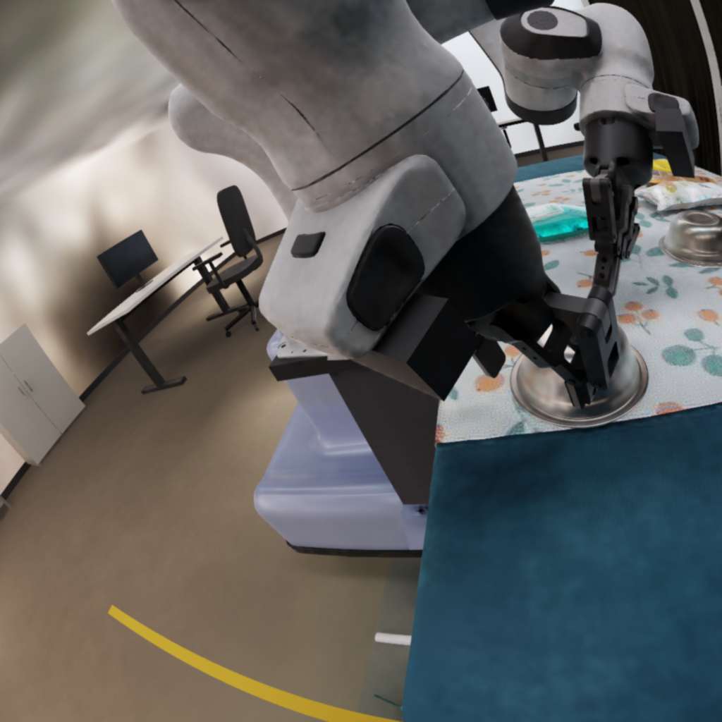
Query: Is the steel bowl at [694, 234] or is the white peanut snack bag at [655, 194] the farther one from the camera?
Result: the white peanut snack bag
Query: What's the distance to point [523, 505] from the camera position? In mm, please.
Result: about 229 millimeters
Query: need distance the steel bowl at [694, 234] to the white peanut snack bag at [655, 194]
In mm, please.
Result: about 206 millimeters
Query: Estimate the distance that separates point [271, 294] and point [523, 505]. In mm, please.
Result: about 213 millimeters
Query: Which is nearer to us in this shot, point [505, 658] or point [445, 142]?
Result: point [445, 142]
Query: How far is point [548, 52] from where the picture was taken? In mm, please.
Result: about 247 millimeters
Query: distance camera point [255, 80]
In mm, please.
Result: about 86 millimeters
